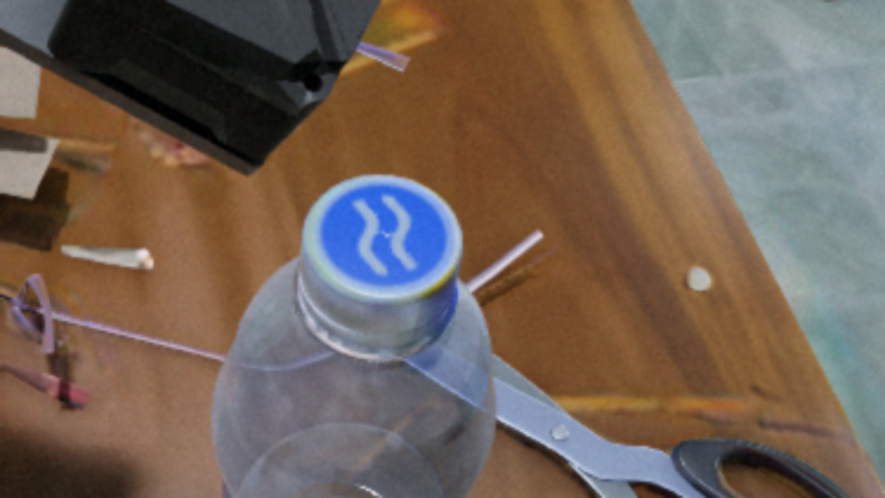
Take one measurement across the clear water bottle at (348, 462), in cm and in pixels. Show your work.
Actual size ≈ 5.8 cm
Edge pixels: (212, 444), (476, 479)
Size in pixels = √((476 - 212)² + (479 - 444)²) = 266 px
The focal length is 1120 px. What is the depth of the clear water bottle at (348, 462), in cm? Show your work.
Depth = focal length × actual size / size in pixels = 1120 × 5.8 / 266 = 24.4 cm
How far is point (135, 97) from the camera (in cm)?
11.9
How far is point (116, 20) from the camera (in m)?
0.11
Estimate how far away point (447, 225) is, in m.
0.21
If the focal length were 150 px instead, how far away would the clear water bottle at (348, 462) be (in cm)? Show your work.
Depth = focal length × actual size / size in pixels = 150 × 5.8 / 266 = 3.3 cm
